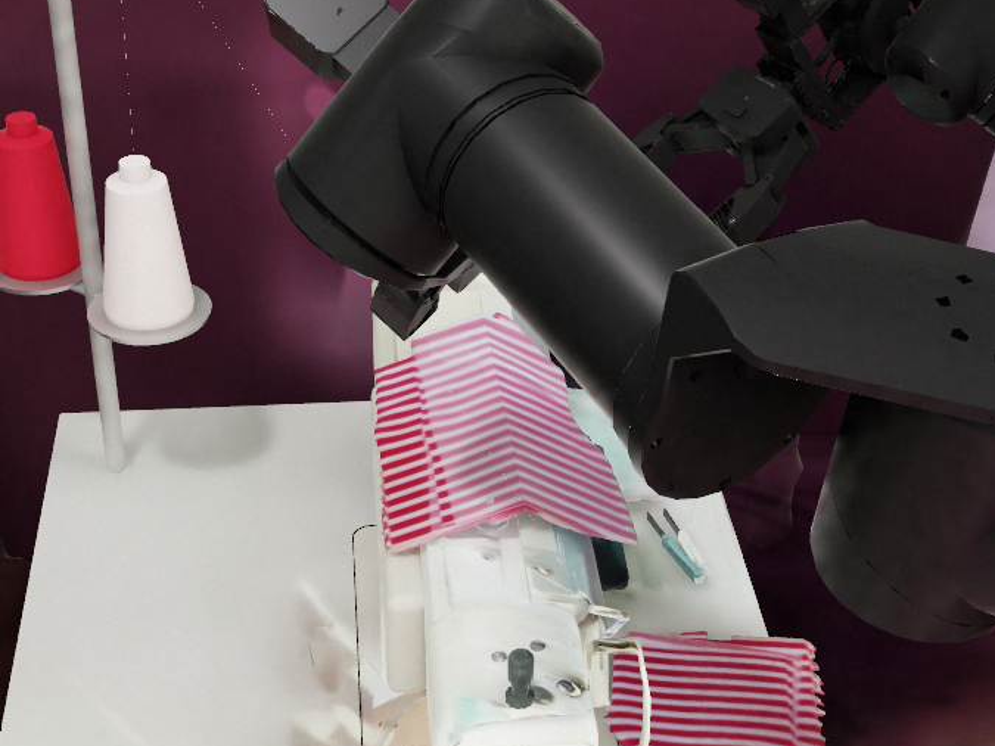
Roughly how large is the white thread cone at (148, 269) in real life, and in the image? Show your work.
Physical span ~ 13.0 cm
Endpoints: (148, 157), (148, 330)
Span in pixels = 330 - 157 = 173 px
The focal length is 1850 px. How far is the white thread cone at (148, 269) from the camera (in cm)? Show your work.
Distance = focal length * physical span / span in pixels = 1850 * 13.0 / 173 = 139.0 cm
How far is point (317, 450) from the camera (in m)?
1.575
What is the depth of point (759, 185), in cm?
135.4
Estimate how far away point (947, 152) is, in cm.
201.2
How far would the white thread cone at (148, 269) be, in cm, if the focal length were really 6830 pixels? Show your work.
Distance = focal length * physical span / span in pixels = 6830 * 13.0 / 173 = 513.2 cm
